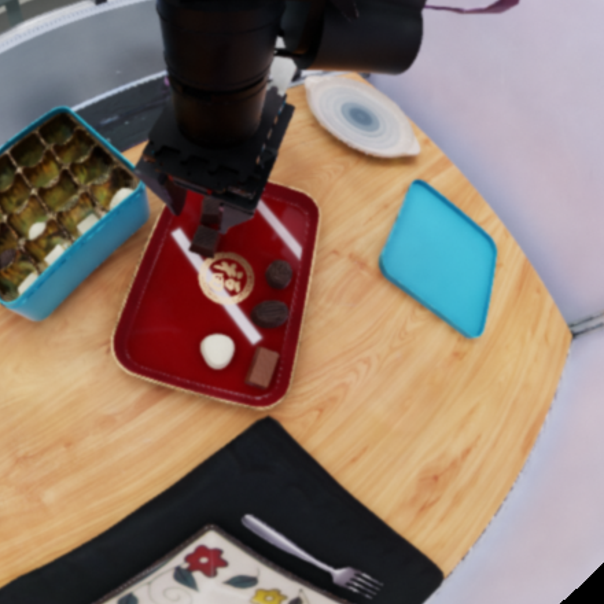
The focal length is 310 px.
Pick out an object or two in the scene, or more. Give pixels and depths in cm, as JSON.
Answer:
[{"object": "dark oval chocolate", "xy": [271, 313], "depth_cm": 29.5}, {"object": "blue box lid", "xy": [445, 254], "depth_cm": 41.2}, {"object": "blue chocolate box", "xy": [74, 275], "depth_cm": 24.0}, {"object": "silver fork", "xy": [341, 578], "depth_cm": 25.0}, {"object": "rectangular floral plate", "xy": [227, 595], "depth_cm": 21.2}]

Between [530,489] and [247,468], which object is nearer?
[247,468]

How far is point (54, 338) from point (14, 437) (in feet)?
0.382

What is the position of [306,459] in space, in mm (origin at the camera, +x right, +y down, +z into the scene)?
(8, 154, 282)

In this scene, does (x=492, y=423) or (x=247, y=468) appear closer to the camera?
(x=247, y=468)

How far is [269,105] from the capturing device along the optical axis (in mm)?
183

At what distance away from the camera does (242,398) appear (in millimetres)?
279

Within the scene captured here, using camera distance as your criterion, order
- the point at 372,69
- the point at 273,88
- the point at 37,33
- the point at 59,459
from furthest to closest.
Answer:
the point at 37,33, the point at 59,459, the point at 273,88, the point at 372,69

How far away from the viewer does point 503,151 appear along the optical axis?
462 mm

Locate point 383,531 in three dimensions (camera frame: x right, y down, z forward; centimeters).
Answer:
(9.5, 25.7, 28.1)

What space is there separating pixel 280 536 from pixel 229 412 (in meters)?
0.139

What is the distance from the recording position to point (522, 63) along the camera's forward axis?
1.057 feet

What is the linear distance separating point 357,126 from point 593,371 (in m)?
0.627

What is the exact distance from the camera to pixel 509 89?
37.2 centimetres

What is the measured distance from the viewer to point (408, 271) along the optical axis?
382 mm

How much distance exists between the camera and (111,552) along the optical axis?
0.196 m

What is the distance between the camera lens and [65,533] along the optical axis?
0.618 feet
